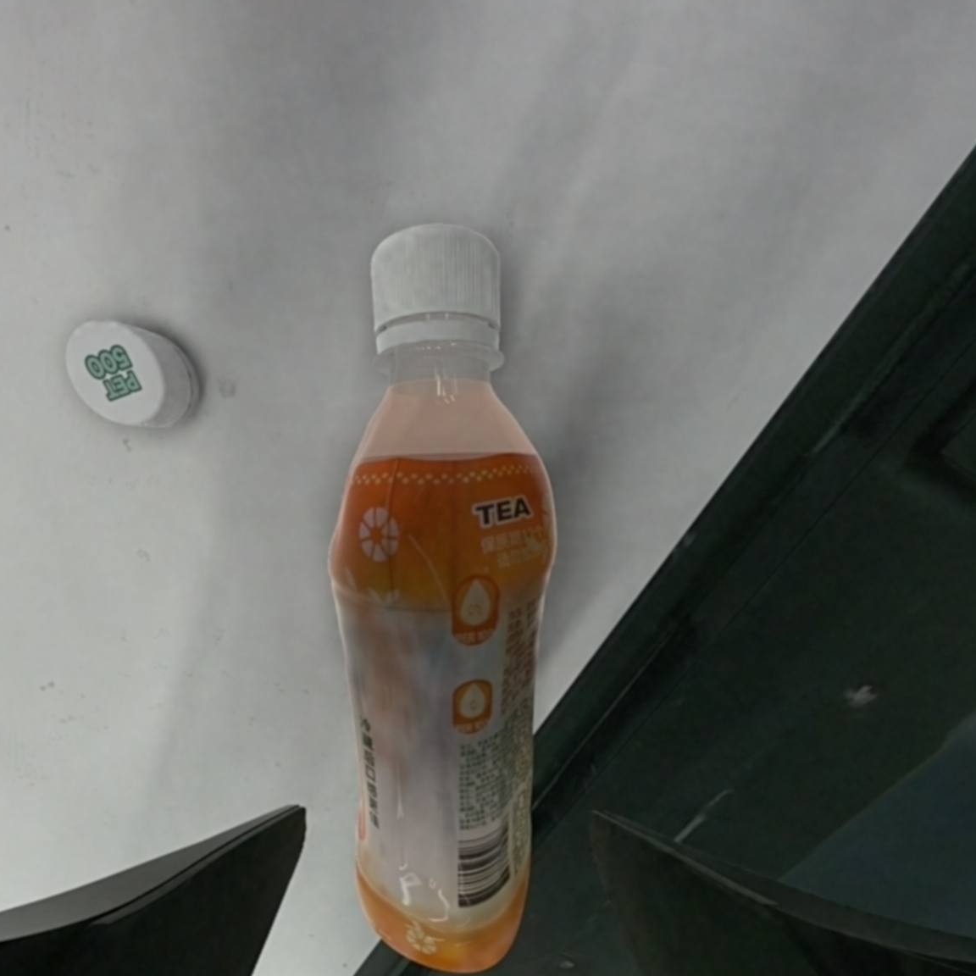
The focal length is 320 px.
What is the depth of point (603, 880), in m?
0.090
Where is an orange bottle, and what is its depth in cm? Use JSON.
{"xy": [411, 626], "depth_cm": 6.7}
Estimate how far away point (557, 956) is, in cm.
20.3
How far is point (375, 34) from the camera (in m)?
0.085
